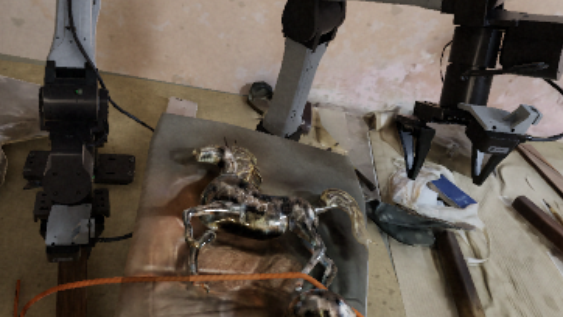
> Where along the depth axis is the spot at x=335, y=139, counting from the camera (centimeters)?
117.3 centimetres
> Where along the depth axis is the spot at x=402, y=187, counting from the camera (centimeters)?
104.5 centimetres
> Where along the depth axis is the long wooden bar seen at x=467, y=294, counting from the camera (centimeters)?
87.2 centimetres
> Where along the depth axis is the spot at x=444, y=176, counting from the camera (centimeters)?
112.4 centimetres
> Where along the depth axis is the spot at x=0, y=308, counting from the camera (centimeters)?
67.2 centimetres
